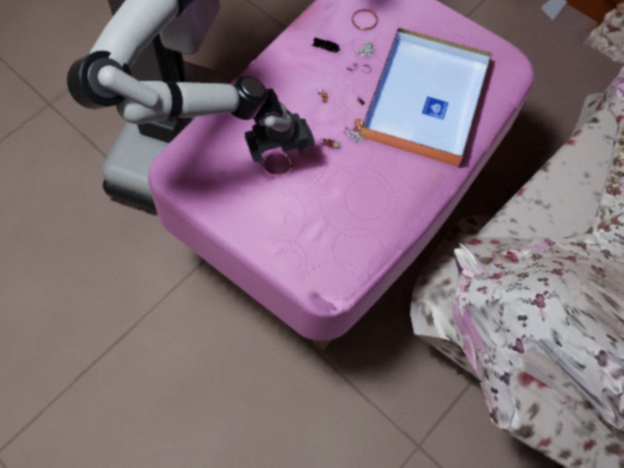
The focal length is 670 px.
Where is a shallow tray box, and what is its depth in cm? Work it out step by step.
Pixel: (419, 103)
Edge pixels: (378, 82), (476, 110)
Size in pixels = sqrt((476 - 378)**2 + (110 - 82)**2) = 102 px
Real size ~ 24.0 cm
Distance = focal length * real size / size in pixels = 670 * 24.0 / 102 = 157.6 cm
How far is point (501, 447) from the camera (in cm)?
179.1
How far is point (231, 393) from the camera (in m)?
1.861
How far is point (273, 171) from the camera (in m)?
1.513
